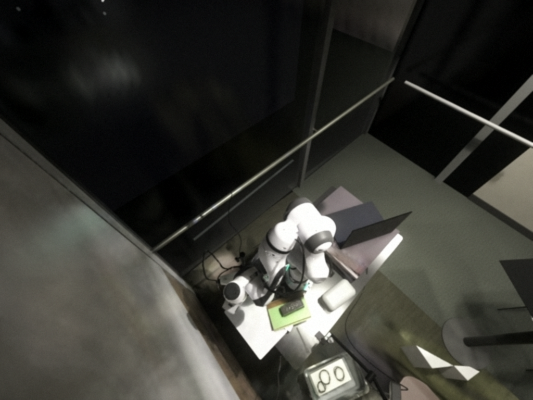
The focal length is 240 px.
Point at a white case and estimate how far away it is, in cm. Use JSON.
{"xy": [328, 297], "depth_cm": 134.1}
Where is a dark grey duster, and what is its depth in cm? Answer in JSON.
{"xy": [290, 306], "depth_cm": 131.4}
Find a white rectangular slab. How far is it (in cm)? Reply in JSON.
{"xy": [326, 378], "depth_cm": 180.5}
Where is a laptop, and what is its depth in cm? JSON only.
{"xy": [352, 222], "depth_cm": 154.5}
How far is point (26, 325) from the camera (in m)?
0.317
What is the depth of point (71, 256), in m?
0.547
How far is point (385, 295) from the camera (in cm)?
225.1
